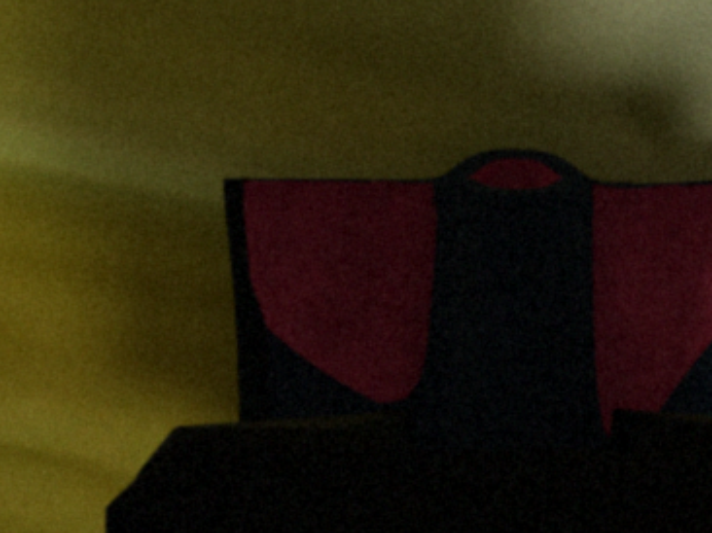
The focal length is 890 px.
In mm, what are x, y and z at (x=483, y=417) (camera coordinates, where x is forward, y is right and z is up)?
(148, 21, -25)

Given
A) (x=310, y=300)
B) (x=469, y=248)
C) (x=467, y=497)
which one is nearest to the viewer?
(x=467, y=497)

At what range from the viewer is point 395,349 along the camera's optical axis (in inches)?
6.42

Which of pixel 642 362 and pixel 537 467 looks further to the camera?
pixel 642 362

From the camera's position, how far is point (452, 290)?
0.15 m

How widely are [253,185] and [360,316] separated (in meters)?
0.03

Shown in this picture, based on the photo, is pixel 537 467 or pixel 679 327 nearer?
pixel 537 467

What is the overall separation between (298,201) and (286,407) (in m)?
0.04

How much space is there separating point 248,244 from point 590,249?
2.31 inches

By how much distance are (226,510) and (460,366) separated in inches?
2.72

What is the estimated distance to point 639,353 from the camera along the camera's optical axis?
0.511ft

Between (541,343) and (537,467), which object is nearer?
(537,467)

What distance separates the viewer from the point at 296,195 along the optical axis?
0.504 feet

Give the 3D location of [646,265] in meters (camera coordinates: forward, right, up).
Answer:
(0.146, 0.049, 0.000)

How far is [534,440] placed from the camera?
0.483 ft

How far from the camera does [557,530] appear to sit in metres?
0.08

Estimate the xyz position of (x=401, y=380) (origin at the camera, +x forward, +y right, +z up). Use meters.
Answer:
(0.166, 0.009, -0.021)

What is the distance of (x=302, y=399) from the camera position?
6.72 inches

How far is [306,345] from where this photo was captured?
16.6 cm

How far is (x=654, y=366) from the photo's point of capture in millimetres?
158

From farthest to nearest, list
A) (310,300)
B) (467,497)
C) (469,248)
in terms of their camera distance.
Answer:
(310,300), (469,248), (467,497)

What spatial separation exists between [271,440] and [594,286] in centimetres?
7.6
